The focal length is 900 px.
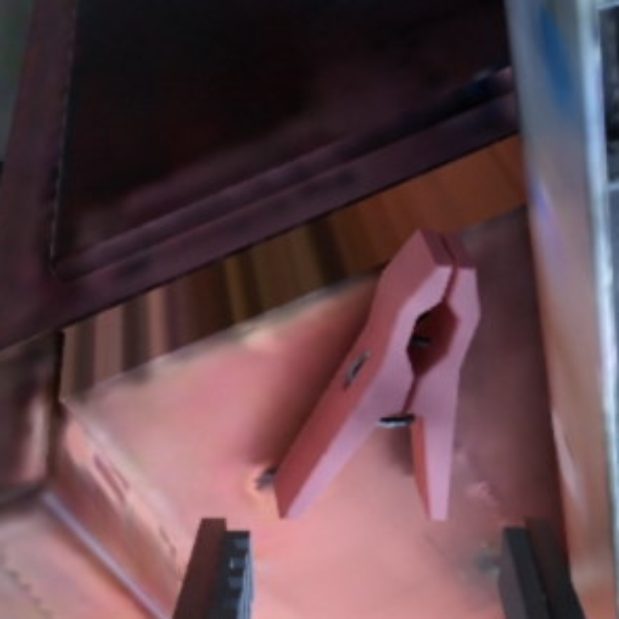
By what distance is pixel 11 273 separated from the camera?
0.18 metres

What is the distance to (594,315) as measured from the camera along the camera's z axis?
0.337 ft

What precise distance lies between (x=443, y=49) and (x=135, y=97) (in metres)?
0.07

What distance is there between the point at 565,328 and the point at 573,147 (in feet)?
0.11

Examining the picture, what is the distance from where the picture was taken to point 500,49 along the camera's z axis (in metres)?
0.16

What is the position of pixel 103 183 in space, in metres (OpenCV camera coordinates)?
(-0.041, -0.025, 0.183)

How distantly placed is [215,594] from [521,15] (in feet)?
0.27

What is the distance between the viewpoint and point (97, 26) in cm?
25.4

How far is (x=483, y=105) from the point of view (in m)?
0.16

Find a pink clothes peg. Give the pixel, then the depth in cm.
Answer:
(422, 271), 12.4 cm

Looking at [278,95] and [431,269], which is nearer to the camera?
[431,269]

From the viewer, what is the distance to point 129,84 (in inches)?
8.46

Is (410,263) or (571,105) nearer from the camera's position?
(571,105)

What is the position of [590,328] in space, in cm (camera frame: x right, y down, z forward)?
(3.3, 0.2, 10.6)

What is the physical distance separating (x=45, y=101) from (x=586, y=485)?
0.571 feet

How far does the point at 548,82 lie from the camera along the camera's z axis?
0.322 feet

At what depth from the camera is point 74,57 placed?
0.24 m
